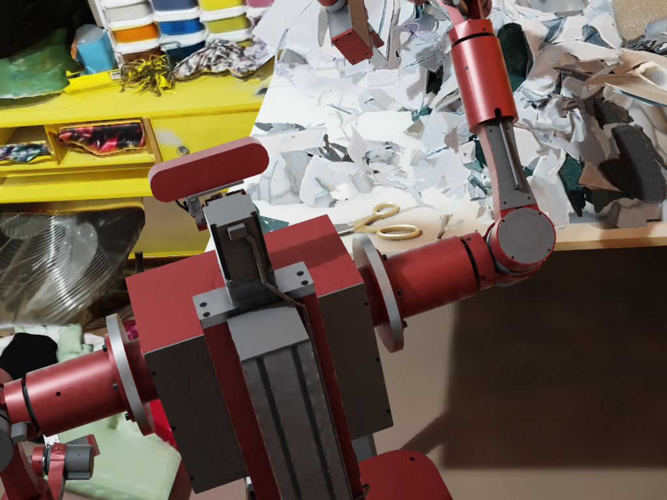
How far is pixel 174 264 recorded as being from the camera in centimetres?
159.9

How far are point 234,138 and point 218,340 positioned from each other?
1478mm

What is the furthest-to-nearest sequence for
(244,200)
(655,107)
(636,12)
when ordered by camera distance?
(636,12) → (655,107) → (244,200)

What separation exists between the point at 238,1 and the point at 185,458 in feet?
4.88

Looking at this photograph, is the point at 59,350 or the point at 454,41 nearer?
the point at 454,41

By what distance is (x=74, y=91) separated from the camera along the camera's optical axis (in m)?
2.85

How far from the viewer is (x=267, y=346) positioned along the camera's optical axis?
125.9 centimetres

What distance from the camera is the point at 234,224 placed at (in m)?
1.25

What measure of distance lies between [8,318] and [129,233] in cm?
52.7

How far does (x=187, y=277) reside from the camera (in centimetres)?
157.0

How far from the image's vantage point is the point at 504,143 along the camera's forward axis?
1.59 m

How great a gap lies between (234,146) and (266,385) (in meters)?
0.33

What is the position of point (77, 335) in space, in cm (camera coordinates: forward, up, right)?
(307.6, -23.4, -69.7)

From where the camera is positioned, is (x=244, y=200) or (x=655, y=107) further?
(x=655, y=107)

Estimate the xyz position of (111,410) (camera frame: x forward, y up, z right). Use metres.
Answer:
(1.545, -0.220, -0.305)

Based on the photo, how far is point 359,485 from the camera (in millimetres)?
1524

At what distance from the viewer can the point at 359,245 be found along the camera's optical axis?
5.253 feet
